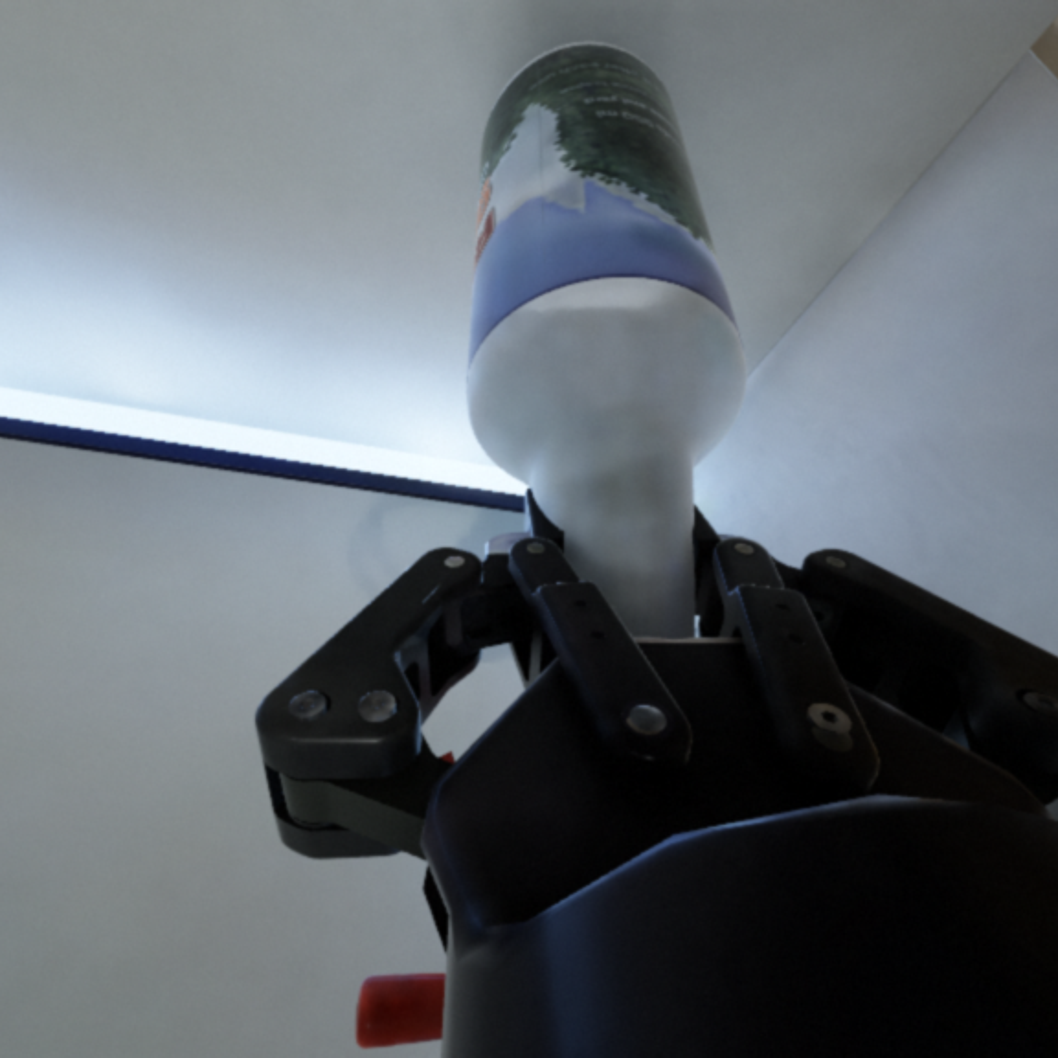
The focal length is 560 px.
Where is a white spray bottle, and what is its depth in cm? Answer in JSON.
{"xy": [651, 322], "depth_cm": 13.9}
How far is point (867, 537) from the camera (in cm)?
30.1
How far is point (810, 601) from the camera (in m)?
0.124
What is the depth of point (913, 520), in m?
0.276
